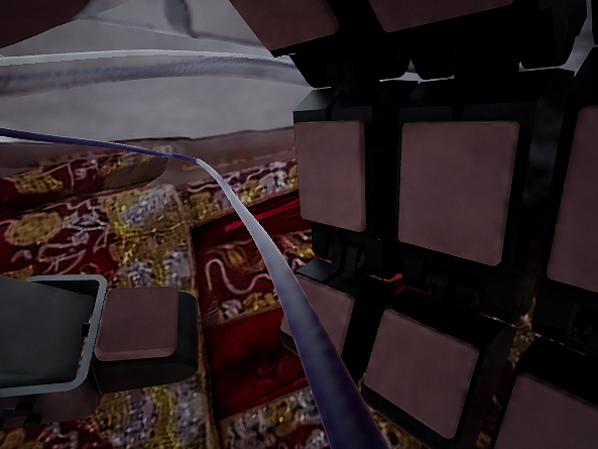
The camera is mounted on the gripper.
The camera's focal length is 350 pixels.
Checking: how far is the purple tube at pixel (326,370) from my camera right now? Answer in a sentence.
Seen from the camera, the purple tube at pixel (326,370) lies at a depth of 3.7 centimeters.
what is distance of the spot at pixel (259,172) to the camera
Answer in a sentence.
In this image, the depth of the spot at pixel (259,172) is roughly 42.8 centimeters.
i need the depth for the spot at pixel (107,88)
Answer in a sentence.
The spot at pixel (107,88) is at a depth of 42.1 centimeters.
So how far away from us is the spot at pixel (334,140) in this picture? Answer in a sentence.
Judging by eye, the spot at pixel (334,140) is 9.3 centimeters from the camera.
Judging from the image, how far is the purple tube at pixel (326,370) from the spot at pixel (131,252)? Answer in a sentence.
The actual distance between the purple tube at pixel (326,370) and the spot at pixel (131,252) is close to 34.9 centimeters.
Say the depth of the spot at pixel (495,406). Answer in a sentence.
The range from the camera to the spot at pixel (495,406) is 32.3 centimeters.
